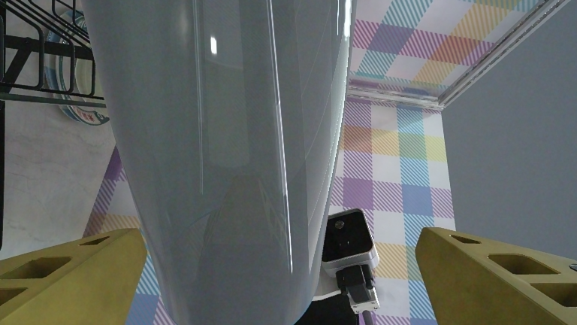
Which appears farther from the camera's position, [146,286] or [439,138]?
[439,138]

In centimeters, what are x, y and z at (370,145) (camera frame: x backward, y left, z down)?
(-86.6, -25.5, -5.2)

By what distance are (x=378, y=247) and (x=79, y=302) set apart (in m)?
0.773

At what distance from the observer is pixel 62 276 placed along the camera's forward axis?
0.202ft

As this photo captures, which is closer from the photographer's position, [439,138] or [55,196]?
[55,196]

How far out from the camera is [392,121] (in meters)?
0.907

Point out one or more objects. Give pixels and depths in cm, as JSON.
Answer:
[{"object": "black dish rack", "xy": [68, 50], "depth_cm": 30.6}]

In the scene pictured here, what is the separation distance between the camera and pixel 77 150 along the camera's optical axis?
0.550 m

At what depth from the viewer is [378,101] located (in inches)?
36.52

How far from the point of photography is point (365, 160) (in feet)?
2.773

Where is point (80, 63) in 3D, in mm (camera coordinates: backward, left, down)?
(-470, 349, -166)

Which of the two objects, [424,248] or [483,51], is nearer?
[424,248]

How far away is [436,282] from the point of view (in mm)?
85

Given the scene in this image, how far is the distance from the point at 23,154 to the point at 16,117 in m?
0.058

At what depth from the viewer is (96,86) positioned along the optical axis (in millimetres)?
472

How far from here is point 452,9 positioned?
0.630 m

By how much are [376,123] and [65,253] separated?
903mm

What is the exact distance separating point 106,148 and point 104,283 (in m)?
0.686
